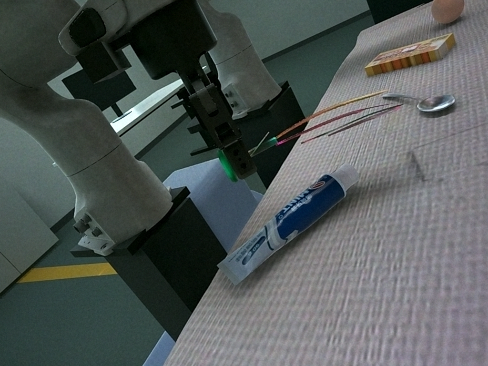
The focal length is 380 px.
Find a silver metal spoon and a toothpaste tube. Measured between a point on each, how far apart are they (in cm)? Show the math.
Silver metal spoon: at (432, 101), depth ~ 53.4 cm
Toothpaste tube: at (289, 220), depth ~ 41.0 cm
Gap across the image ~ 26.6 cm
Depth gap = 53.4 - 41.0 = 12.4 cm
Distance = sqrt(gap across the image**2 + depth gap**2) = sqrt(26.6**2 + 12.4**2) = 29.3 cm
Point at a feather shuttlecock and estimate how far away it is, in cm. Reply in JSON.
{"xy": [251, 153], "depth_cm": 40.6}
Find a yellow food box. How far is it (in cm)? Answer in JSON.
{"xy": [414, 55], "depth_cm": 68.8}
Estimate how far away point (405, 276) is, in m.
0.31
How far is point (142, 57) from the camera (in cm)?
34.5
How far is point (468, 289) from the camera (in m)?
0.27
